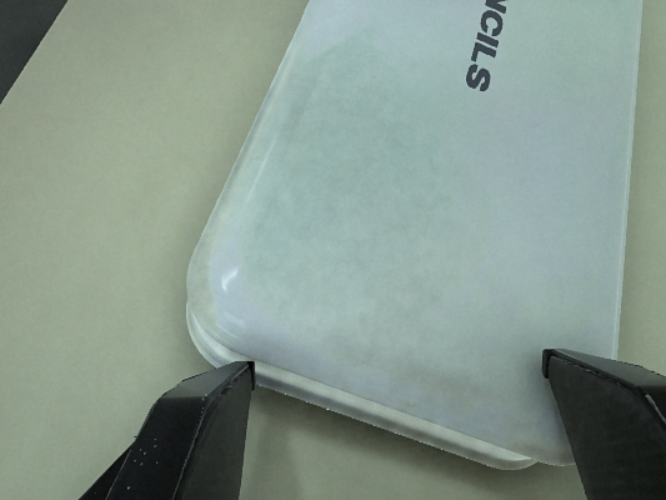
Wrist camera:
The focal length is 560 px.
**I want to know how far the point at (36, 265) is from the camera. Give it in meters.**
Estimated at 0.125 m.

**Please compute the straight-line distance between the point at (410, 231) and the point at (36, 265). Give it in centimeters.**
8.2 cm or so.

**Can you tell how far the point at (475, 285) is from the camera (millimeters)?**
108 mm, roughly.

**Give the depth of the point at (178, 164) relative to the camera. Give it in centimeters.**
I'd say 14.2 cm.

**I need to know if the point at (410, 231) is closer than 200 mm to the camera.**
Yes

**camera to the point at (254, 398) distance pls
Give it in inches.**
The point at (254, 398) sits about 4.8 in away.

